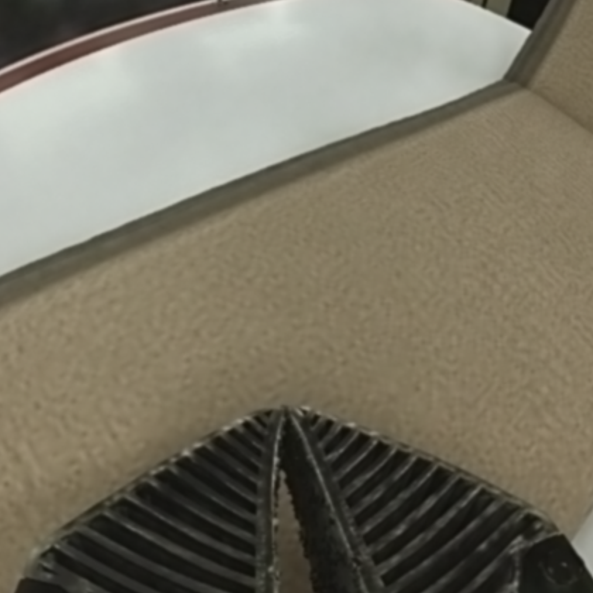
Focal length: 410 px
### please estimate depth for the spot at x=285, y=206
13.9 cm

